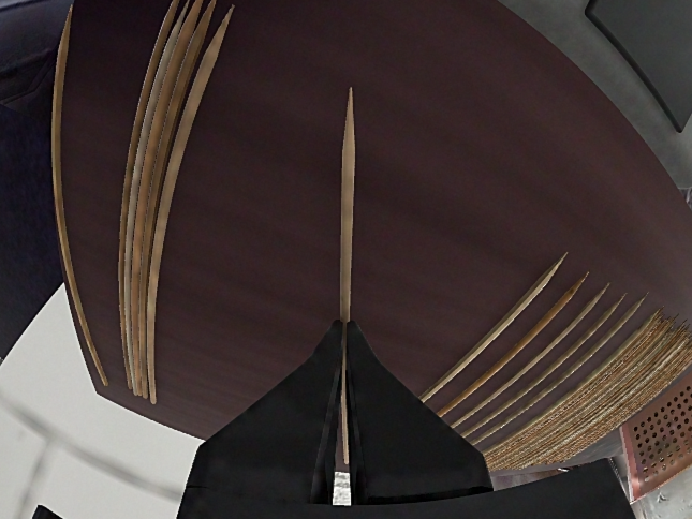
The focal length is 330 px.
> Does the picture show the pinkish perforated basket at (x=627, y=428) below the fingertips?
yes
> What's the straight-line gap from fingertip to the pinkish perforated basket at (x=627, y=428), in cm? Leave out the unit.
41.2
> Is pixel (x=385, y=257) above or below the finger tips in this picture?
above
